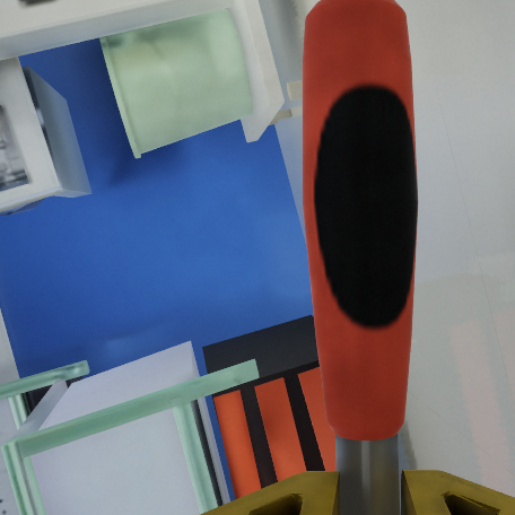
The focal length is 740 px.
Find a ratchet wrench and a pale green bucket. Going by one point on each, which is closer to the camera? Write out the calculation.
Ratchet wrench: at (338, 147), depth ≈ 8.9 cm
Pale green bucket: at (207, 86), depth ≈ 173.8 cm
Comparison: 8.9 < 173.8
Answer: ratchet wrench
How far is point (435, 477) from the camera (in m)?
0.09
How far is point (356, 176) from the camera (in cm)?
8.8
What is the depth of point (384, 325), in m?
0.09
